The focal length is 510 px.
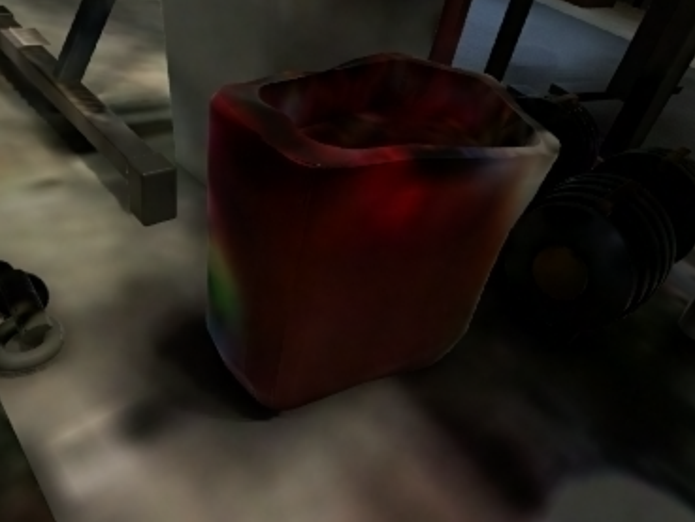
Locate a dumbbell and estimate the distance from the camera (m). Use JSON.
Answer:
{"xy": [616, 215], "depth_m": 0.593}

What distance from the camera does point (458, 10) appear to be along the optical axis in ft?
1.932

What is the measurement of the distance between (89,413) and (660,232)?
66.7cm

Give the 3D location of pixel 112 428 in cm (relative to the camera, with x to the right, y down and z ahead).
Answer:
(-21.4, 15.3, 50.2)

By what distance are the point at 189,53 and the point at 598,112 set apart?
1299 millimetres

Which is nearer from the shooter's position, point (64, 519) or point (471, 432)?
point (64, 519)

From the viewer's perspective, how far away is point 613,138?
3.296 feet

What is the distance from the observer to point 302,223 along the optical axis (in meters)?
0.372

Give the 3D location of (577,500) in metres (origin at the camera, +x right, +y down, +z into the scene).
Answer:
(0.243, 0.249, 0.525)

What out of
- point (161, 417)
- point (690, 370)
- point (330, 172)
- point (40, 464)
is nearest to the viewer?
point (330, 172)

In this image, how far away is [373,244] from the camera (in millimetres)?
411

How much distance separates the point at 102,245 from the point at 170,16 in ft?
1.030

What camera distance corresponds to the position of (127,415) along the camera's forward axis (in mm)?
514

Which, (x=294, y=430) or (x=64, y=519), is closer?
(x=64, y=519)

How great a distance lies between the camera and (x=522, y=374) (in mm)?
644

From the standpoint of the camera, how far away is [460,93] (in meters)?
0.552

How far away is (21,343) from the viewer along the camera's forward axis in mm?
553

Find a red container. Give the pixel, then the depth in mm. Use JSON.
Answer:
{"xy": [394, 225], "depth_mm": 405}

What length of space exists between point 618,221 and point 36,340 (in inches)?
25.69
